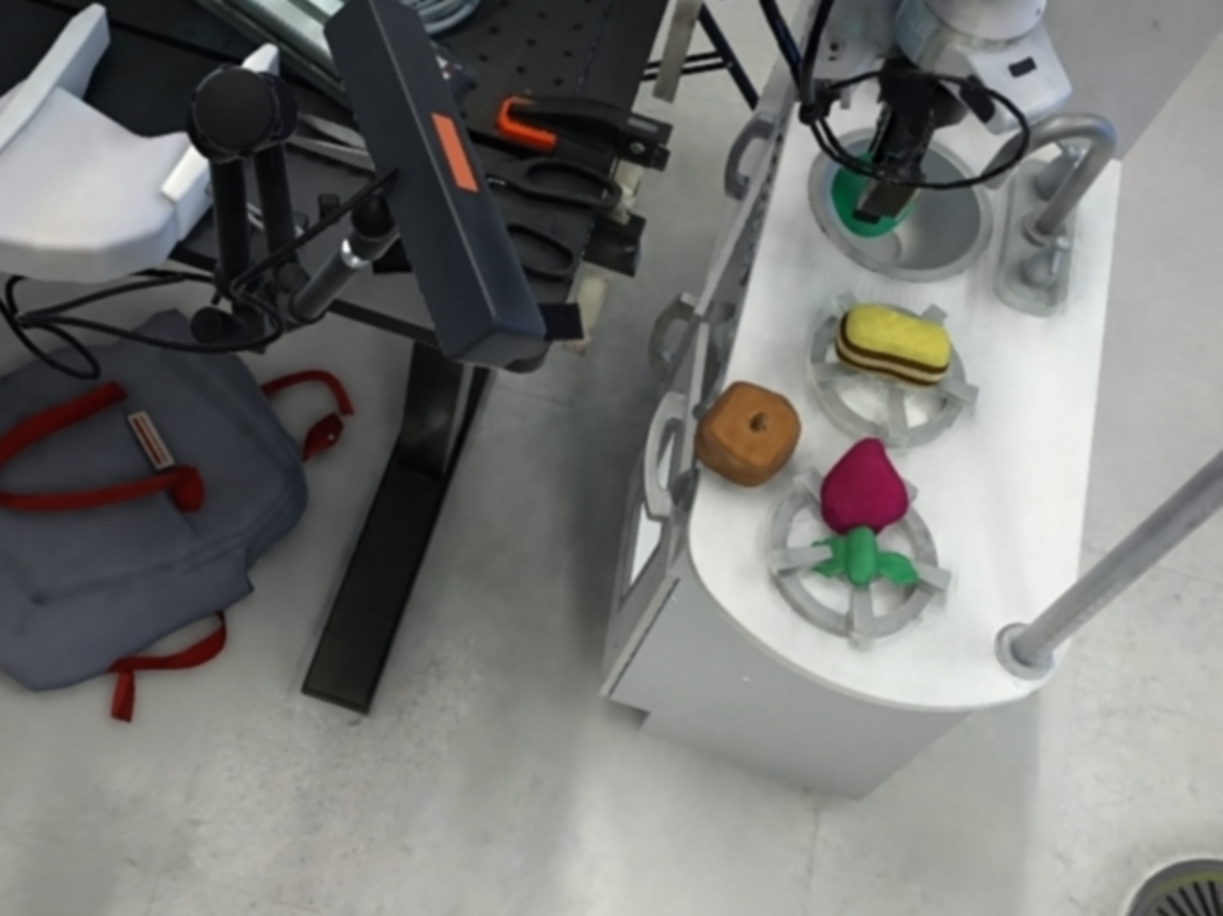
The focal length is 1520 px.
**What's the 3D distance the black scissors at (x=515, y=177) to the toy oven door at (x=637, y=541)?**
0.615 metres

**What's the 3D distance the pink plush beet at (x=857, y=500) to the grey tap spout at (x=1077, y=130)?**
0.341 metres

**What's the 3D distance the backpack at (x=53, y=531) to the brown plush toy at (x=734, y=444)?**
0.705 metres

